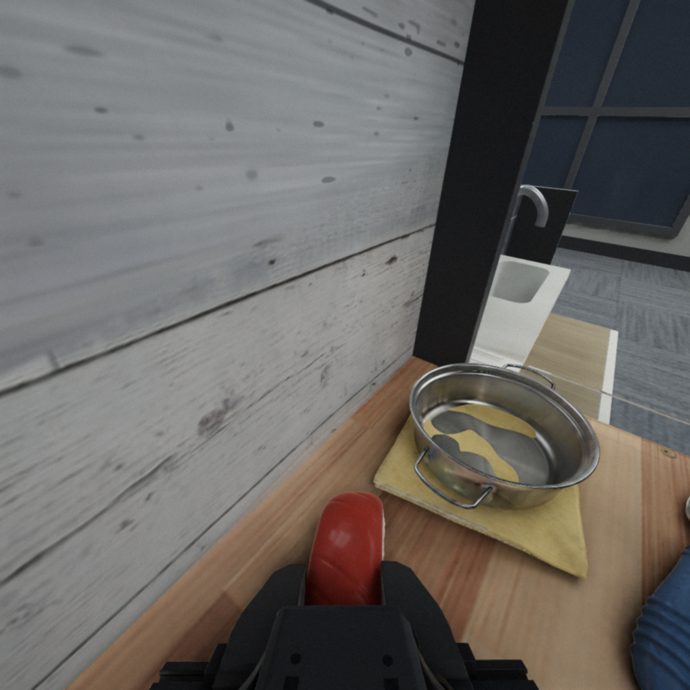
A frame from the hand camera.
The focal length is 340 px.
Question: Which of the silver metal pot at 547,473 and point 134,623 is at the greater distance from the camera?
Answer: the silver metal pot at 547,473

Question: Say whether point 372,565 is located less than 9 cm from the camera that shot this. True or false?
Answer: false

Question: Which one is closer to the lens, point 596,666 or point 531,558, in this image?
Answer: point 596,666

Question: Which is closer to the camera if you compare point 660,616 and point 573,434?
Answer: point 660,616

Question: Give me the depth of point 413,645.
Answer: about 6.3 cm

